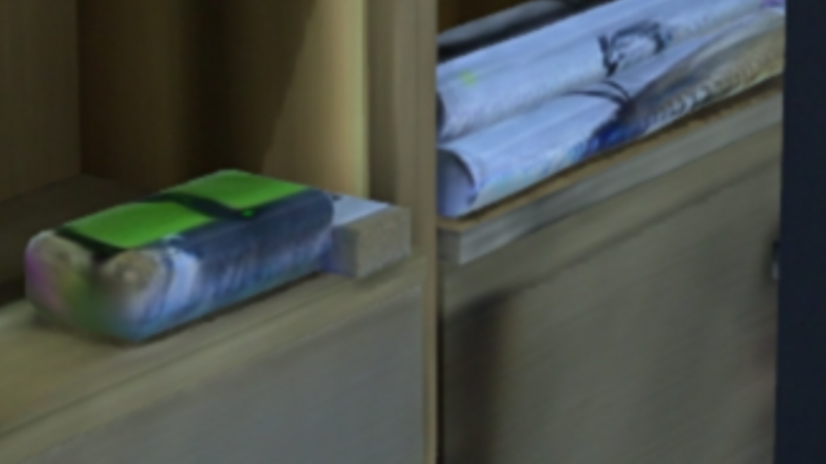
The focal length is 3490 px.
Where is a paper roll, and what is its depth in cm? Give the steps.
Location: (654, 24)
Edges: (580, 12), (607, 78)
Span in the image = √((607 - 580)² + (78 - 12)²) = 71 px
Real span ≈ 5.2 cm
Distance = focal length × real span / span in the image = 3490 × 5.2 / 71 = 255.6 cm
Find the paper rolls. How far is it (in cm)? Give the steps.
Location: (746, 57)
Edges: (597, 84), (623, 144)
Span in the image = √((623 - 597)² + (144 - 84)²) = 65 px
Real span ≈ 4.9 cm
Distance = focal length × real span / span in the image = 3490 × 4.9 / 65 = 263.1 cm
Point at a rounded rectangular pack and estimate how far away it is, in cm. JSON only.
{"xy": [186, 234], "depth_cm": 219.9}
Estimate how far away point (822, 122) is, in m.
2.252
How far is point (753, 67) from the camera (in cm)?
270.7
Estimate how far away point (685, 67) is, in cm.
264.2
